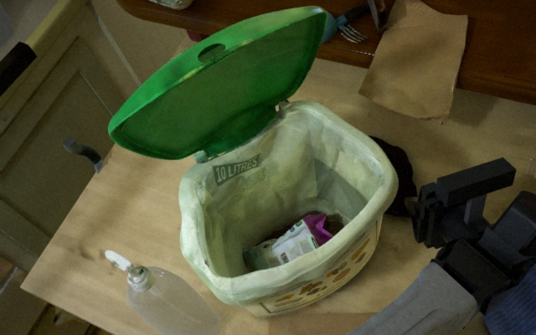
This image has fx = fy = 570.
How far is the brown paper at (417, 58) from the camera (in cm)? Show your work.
Physical size ≈ 12.9 cm
Edges: (377, 46), (458, 71)
Size in pixels = √((458 - 377)² + (71 - 46)²) = 85 px
Distance from the camera = focal length × physical size / size in pixels = 570 × 12.9 / 85 = 86.5 cm
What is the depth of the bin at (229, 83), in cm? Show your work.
Physical size ≈ 27.5 cm
Edges: (127, 149), (323, 34)
Size in pixels = √((323 - 127)² + (149 - 34)²) = 227 px
Distance from the camera = focal length × physical size / size in pixels = 570 × 27.5 / 227 = 69.1 cm
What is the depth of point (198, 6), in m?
1.040
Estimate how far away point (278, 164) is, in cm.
81.4
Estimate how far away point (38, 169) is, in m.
1.517
